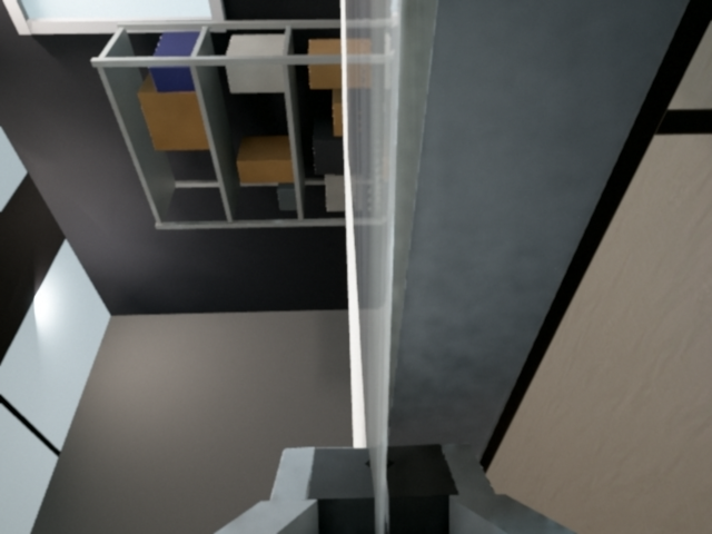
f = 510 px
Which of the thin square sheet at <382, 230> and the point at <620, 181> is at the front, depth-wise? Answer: the thin square sheet at <382, 230>
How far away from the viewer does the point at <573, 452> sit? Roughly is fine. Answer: 154 centimetres
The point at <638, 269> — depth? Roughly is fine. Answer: 118 centimetres
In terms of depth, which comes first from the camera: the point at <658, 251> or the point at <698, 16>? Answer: the point at <698, 16>
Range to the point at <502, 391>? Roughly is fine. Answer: 9 centimetres
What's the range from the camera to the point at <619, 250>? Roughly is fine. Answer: 126 centimetres
